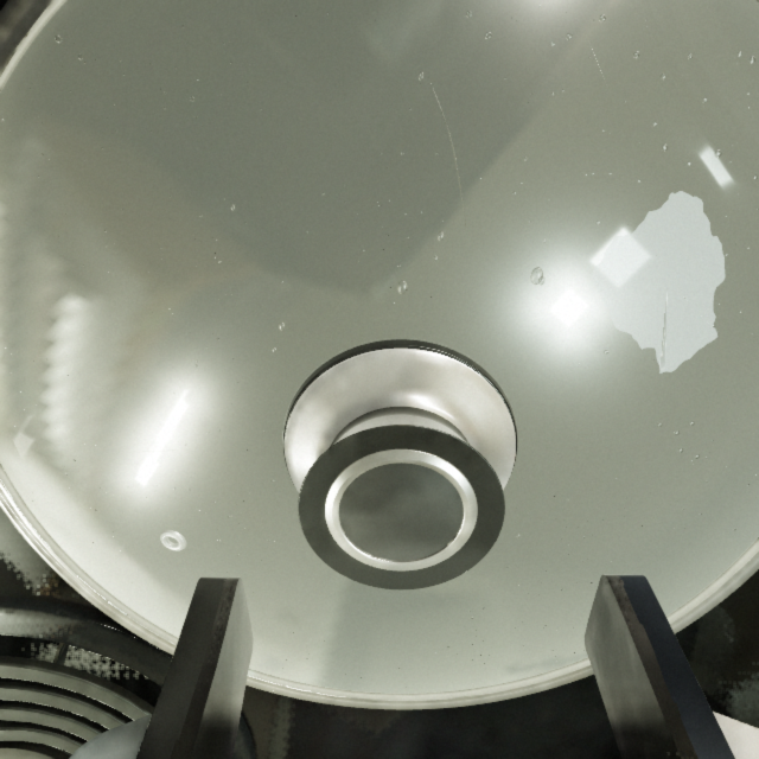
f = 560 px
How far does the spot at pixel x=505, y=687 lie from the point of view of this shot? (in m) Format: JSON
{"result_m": 0.215}
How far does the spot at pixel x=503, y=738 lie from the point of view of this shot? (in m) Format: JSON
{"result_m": 0.246}
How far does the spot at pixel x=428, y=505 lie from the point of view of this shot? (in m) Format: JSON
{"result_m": 0.123}
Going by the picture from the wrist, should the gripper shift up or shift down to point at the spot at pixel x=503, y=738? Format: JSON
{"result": "down"}
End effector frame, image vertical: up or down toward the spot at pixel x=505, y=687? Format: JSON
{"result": "down"}
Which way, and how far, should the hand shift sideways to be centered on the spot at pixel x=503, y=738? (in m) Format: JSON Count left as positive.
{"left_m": -0.047}
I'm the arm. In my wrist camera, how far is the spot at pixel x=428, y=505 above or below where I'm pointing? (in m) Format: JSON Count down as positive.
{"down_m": -0.006}
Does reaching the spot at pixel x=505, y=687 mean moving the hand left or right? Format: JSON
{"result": "right"}
